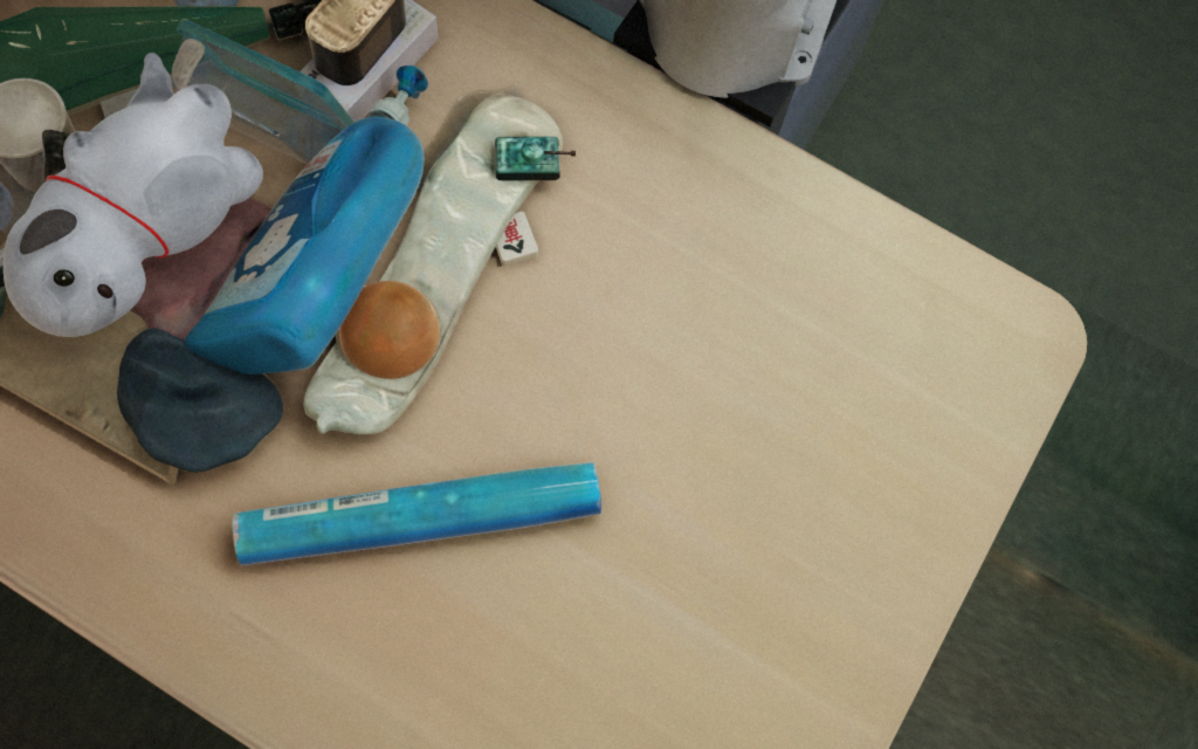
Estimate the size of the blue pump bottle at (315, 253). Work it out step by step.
Real span ≈ 24.7 cm
Opposite edges: (236, 370), (404, 124)
Apparent span = √((404 − 236)² + (370 − 124)²) = 298 px
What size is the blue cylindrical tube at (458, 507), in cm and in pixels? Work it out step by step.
Real span ≈ 29.0 cm
Opposite edges: (232, 540), (600, 487)
Apparent span = √((600 − 232)² + (540 − 487)²) = 372 px
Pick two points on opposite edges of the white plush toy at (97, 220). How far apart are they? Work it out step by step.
Real span ≈ 22.9 cm
Opposite edges: (11, 302), (227, 98)
Apparent span = √((227 − 11)² + (302 − 98)²) = 297 px
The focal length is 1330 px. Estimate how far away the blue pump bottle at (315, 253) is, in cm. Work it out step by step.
Depth = focal length × real span ÷ apparent span = 1330 × 24.7 ÷ 298 = 110.2 cm
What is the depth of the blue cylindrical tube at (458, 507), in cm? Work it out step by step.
Depth = focal length × real span ÷ apparent span = 1330 × 29.0 ÷ 372 = 103.7 cm
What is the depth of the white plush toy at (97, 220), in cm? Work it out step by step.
Depth = focal length × real span ÷ apparent span = 1330 × 22.9 ÷ 297 = 102.5 cm
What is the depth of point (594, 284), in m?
1.17
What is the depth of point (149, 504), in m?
1.08
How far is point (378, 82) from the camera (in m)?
1.20
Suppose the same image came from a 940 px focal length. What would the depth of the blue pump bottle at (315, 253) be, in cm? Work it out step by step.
Depth = focal length × real span ÷ apparent span = 940 × 24.7 ÷ 298 = 77.9 cm
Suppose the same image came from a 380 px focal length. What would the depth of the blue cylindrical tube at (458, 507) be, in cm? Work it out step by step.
Depth = focal length × real span ÷ apparent span = 380 × 29.0 ÷ 372 = 29.6 cm
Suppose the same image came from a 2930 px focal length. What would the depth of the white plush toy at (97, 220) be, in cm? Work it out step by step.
Depth = focal length × real span ÷ apparent span = 2930 × 22.9 ÷ 297 = 225.9 cm
